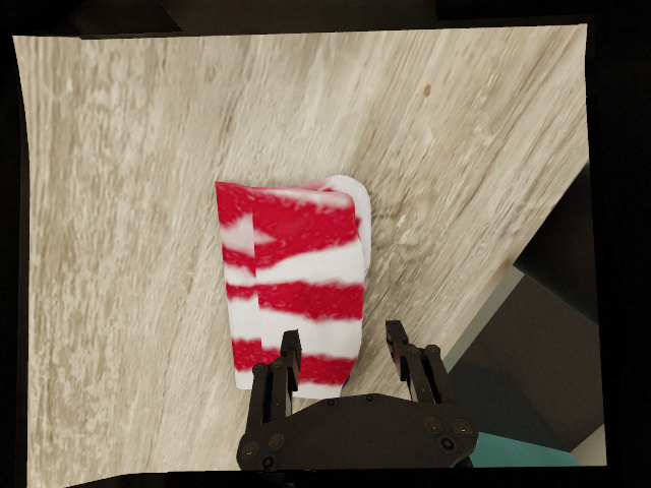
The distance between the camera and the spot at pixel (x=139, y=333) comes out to 25.5 centimetres.
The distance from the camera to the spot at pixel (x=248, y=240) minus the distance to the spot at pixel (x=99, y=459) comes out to -11.0 centimetres.
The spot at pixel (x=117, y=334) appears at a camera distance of 25.5 centimetres.
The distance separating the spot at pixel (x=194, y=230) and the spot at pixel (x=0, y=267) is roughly 22.4 centimetres.
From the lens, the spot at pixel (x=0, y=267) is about 1.2 centimetres away.
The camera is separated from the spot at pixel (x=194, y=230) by 21.8 centimetres.
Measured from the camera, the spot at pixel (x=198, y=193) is 20.7 centimetres away.
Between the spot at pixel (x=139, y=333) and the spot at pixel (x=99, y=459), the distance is 20.2 centimetres.
